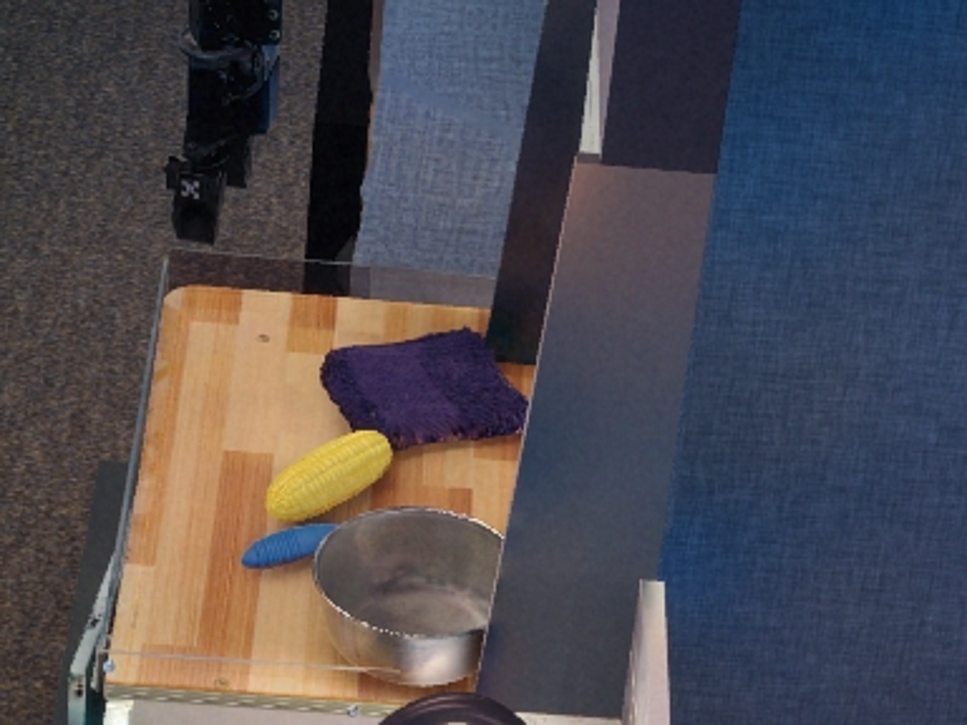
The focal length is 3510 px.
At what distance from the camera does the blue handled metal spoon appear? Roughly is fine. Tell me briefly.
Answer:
About 2.0 m from the camera.
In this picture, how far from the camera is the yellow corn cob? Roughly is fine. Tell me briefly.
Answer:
Looks like 2.0 m.
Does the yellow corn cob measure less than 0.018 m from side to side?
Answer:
No
